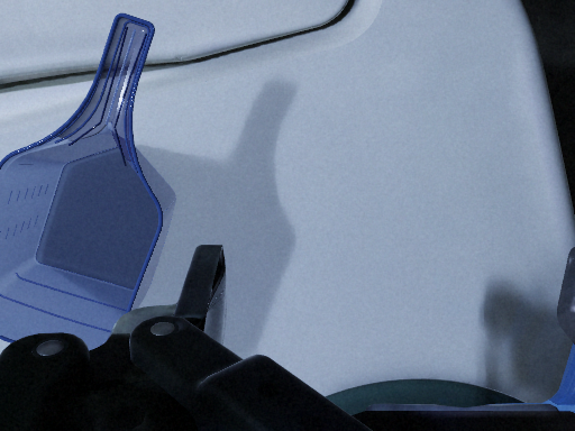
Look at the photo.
**Question:** Which side would I find the surface at (508, 191) on relative to my fingers, left or right?
a. left
b. right
**Answer:** b

**Question:** Side offset from my fingertips to the surface at (450, 136)?
a. 5.2 cm to the right
b. 5.2 cm to the left
**Answer:** a

**Question:** Give the lateral move that would center the gripper on the surface at (516, 391).
a. 8.8 cm to the right
b. 8.8 cm to the left
**Answer:** a

**Question:** How far to go forward till I'm level with the surface at (516, 391)?
a. 10.3 cm
b. 47.0 cm
c. 100.3 cm
d. 22.0 cm
**Answer:** a

**Question:** Tool tip moves 9.3 cm along its heading. Still short of the surface at (450, 136) afterwards?
a. Yes
b. No
**Answer:** a

**Question:** After a 6 cm push forward along its pointing axis, is the end effector still shy of the surface at (508, 191)?
a. Yes
b. No
**Answer:** a

